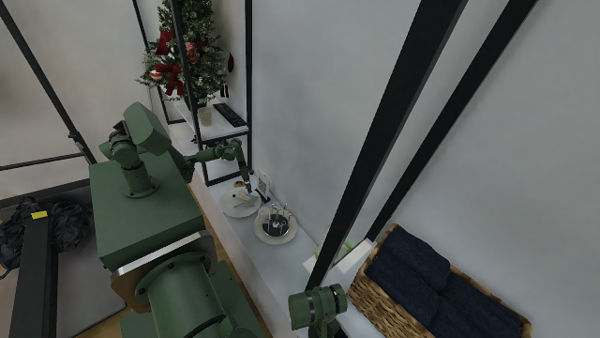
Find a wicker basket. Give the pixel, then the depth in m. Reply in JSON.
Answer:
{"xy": [397, 322], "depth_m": 0.533}

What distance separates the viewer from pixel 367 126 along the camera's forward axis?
2.415ft

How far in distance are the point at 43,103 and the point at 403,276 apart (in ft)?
8.164

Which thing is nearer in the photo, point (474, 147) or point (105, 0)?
point (474, 147)

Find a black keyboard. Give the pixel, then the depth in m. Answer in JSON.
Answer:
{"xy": [232, 118], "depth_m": 1.486}

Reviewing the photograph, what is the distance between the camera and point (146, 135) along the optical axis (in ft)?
1.190

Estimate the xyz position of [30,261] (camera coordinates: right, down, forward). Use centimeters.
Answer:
(-160.1, 54.8, 120.3)

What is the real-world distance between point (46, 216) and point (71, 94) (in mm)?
922

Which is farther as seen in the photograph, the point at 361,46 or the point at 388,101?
the point at 361,46

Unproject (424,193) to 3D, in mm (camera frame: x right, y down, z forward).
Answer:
(400, 80, 653)

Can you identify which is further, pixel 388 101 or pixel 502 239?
pixel 502 239

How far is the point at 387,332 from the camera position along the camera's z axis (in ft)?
1.943

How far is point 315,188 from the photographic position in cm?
109.3

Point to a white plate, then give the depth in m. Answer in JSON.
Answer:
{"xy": [292, 223], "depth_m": 1.331}

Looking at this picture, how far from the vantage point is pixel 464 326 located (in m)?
0.500

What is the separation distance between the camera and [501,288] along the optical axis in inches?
22.44

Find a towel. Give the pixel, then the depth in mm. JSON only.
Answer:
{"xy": [388, 276], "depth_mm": 553}

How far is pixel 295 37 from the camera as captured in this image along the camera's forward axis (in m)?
0.866

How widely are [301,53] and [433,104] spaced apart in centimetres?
57.5

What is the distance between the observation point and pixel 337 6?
26.76 inches

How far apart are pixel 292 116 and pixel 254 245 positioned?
0.772 m
